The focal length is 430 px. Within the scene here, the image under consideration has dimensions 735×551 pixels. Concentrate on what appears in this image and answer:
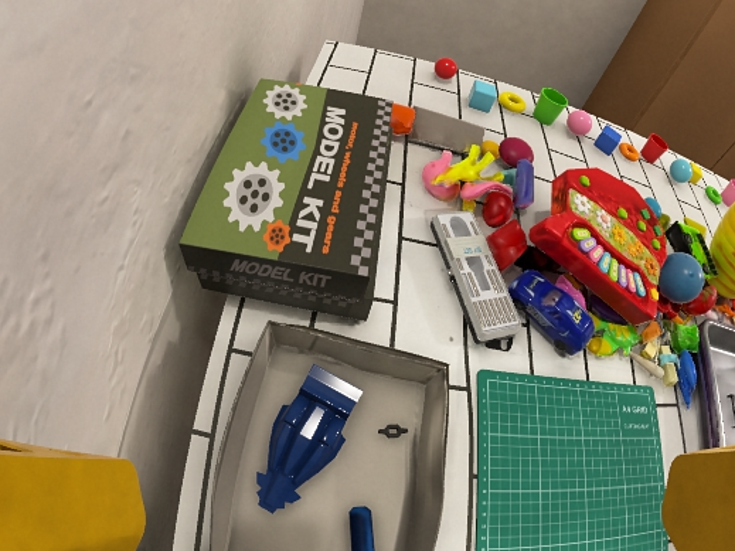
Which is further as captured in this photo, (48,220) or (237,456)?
(237,456)

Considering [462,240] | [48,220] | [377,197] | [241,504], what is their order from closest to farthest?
[48,220]
[241,504]
[377,197]
[462,240]

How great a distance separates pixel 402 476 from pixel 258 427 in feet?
0.392

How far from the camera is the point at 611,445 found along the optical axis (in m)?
0.343

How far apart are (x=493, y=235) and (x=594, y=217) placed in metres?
0.112

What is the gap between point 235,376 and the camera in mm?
332

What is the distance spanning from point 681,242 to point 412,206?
0.367 meters

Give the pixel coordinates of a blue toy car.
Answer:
[565,336]

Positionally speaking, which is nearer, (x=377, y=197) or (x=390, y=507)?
(x=390, y=507)

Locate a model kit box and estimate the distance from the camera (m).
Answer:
(320, 193), 0.342 m

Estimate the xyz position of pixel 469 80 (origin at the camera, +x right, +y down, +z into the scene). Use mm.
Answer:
(163, -322, 637)

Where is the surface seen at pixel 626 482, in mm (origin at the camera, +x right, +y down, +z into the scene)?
(249, 199, 324)

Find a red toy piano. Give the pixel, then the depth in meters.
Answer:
(604, 210), 0.408 meters

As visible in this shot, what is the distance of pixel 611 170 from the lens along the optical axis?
0.585 m

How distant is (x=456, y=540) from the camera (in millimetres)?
287

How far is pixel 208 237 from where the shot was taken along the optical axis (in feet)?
0.993

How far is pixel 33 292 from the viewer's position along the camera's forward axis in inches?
5.86

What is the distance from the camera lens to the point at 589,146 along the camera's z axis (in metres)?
0.607

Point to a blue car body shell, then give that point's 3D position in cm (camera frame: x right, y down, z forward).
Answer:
(298, 446), at (-5.2, 12.4, 29.1)

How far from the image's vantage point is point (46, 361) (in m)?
0.163

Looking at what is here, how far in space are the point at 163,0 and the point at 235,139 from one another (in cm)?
17.1
